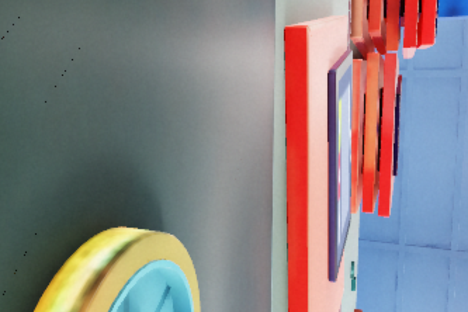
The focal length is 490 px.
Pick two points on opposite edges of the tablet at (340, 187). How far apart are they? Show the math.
Real span ≈ 25.0 cm
Opposite edges: (340, 56), (340, 262)
Span in pixels = 262 - 56 = 206 px
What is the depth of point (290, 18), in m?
0.421
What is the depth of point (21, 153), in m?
0.131
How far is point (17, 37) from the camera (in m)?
0.128
